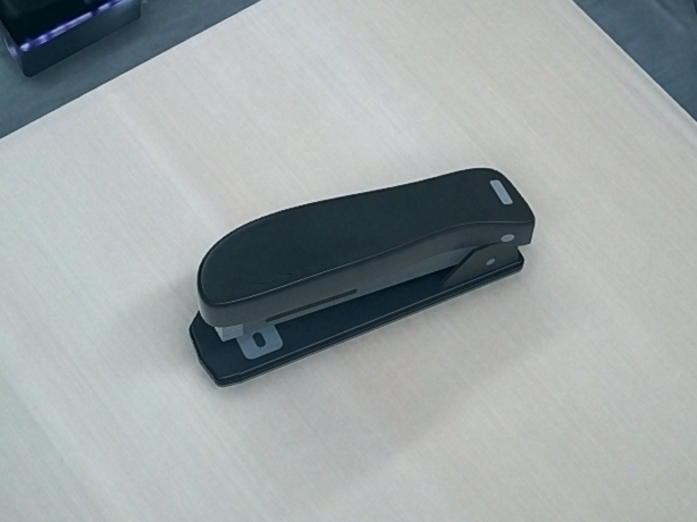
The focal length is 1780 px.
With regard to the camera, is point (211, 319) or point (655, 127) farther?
point (655, 127)

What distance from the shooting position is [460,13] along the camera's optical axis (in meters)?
0.701

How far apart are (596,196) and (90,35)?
3.323ft

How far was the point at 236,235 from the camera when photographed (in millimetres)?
576

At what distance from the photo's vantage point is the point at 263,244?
57.8 cm

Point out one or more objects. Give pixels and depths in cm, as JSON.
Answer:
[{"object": "black stapler", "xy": [267, 287], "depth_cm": 56.6}]

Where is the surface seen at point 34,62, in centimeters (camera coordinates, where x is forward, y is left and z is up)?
(157.4, 27.8, 17.5)

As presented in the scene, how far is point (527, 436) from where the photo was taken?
601mm

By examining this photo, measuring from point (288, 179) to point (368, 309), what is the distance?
66 mm

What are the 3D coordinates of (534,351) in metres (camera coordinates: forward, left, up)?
(0.619, -0.065, -0.031)

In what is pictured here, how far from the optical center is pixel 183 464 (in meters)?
0.592

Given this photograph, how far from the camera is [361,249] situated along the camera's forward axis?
58.5 cm

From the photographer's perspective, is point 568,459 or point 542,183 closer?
point 568,459

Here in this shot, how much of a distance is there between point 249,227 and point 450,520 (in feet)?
0.382

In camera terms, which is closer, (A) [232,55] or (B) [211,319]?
(B) [211,319]

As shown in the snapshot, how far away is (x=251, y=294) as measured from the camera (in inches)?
22.23

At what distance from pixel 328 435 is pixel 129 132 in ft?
0.479

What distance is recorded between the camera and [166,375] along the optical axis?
610 millimetres
